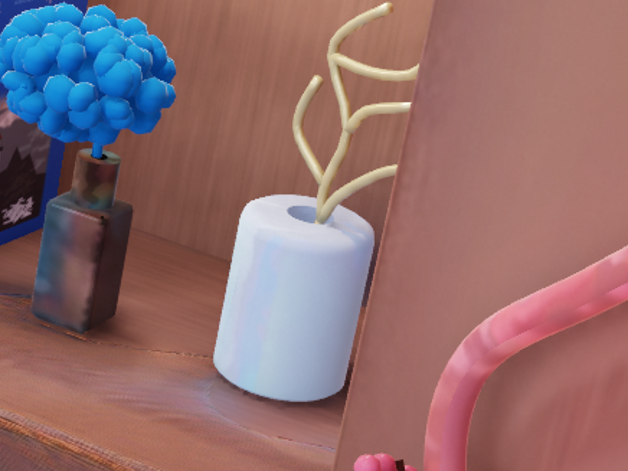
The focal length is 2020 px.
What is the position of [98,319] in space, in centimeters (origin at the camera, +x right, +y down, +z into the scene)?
(-12.7, 4.9, 120.5)

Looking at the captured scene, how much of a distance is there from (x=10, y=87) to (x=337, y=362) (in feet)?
0.80

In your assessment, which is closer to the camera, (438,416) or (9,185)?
(438,416)

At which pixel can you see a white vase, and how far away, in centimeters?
(272, 342), 115.2 centimeters

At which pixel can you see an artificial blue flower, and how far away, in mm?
[108, 88], 1105 mm

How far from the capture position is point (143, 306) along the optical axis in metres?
1.26

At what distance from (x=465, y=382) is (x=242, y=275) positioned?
0.990 ft

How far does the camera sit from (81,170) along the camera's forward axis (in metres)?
1.18

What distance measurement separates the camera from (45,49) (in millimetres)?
1107

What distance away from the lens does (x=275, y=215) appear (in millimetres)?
1155

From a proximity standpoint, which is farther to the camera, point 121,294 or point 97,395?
point 121,294

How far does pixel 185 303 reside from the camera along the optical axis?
127.5cm

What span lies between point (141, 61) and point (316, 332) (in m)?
0.18

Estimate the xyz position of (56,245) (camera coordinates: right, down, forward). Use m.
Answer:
(-0.150, 0.006, 1.186)

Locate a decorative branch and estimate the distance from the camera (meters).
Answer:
(349,189), 1.136 meters

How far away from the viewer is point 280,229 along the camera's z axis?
113.7 centimetres

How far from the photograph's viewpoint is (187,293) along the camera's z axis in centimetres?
129.1

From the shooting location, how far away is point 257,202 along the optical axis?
46.07 inches

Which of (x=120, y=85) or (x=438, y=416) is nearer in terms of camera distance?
(x=438, y=416)

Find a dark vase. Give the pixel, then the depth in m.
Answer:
(88,252), 1.179 m

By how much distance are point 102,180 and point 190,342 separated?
11.7cm
